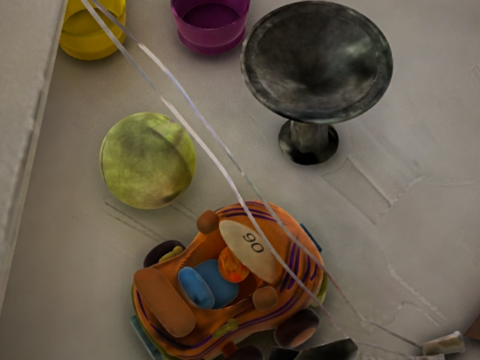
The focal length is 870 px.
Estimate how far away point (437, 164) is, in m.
0.604
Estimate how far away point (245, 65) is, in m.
0.540
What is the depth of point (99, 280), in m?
0.570
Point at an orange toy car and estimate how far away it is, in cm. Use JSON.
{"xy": [197, 308], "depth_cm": 50.3}
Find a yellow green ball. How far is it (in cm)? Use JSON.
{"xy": [141, 174], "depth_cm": 54.5}
